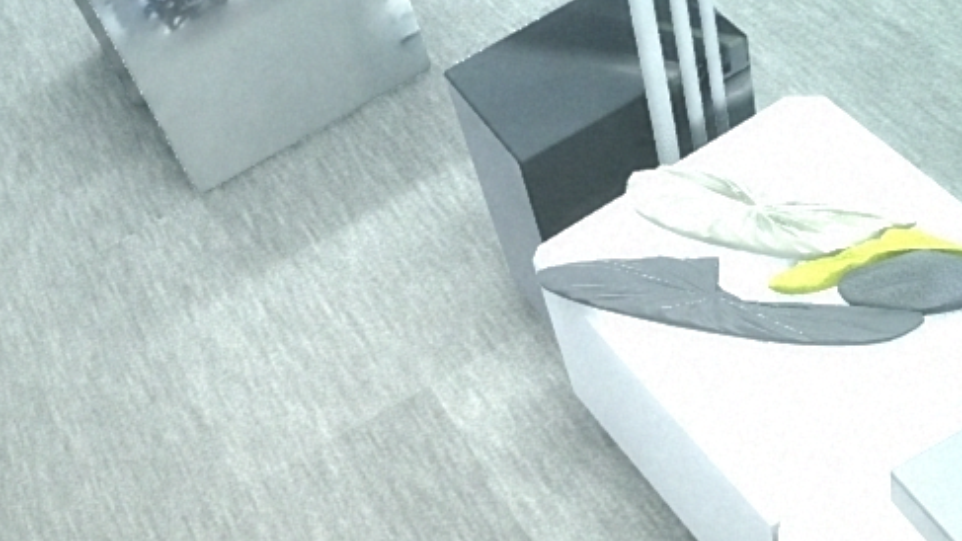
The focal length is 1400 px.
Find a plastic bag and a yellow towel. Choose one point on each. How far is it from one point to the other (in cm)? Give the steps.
Plastic bag: at (654, 198), depth ≈ 259.2 cm
Yellow towel: at (795, 279), depth ≈ 240.0 cm
Difference across the image ≈ 26.3 cm
Depth difference = 259.2 - 240.0 = 19.2 cm
Straight-line distance = √(difference across the image² + depth difference²) = √(26.3² + 19.2²) = 32.6 cm
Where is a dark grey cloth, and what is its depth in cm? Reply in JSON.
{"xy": [951, 283], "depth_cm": 230.1}
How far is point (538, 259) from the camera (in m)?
2.679
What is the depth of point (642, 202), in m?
2.604
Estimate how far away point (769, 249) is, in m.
2.458
